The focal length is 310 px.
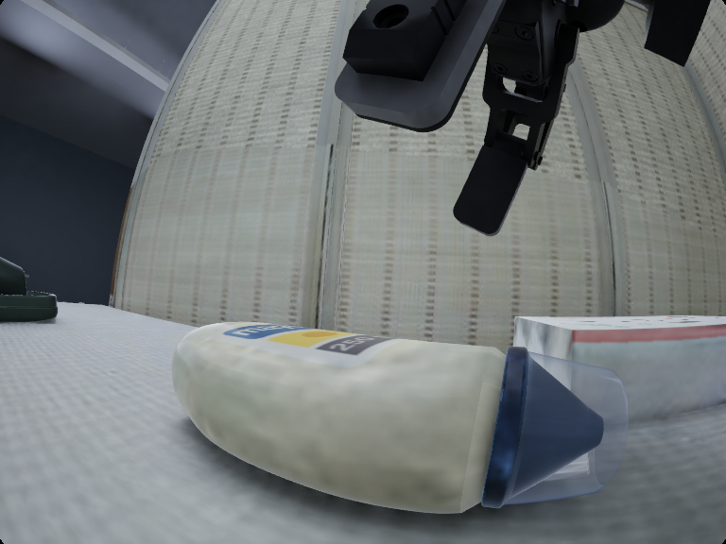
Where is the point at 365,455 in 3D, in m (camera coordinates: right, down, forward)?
(0.000, 0.037, 0.056)

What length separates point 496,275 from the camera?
0.430 metres

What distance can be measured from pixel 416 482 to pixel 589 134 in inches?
24.35

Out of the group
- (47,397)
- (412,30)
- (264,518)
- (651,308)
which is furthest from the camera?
(651,308)

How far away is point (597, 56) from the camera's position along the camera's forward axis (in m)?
0.435

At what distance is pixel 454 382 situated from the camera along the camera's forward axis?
61mm

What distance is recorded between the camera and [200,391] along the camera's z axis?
75mm

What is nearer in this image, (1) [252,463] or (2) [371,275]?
(1) [252,463]

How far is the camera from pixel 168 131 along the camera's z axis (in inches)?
22.36

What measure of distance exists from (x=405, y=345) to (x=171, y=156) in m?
0.690

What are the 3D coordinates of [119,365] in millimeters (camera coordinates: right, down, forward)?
(-163, 63, 156)

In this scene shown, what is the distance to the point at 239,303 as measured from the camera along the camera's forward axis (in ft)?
1.600

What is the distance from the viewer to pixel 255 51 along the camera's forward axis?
56.7cm

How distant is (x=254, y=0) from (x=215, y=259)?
769 mm

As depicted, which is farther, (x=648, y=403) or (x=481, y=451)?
(x=648, y=403)

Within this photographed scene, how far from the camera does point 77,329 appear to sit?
23.3 centimetres

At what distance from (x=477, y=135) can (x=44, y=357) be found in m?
0.600
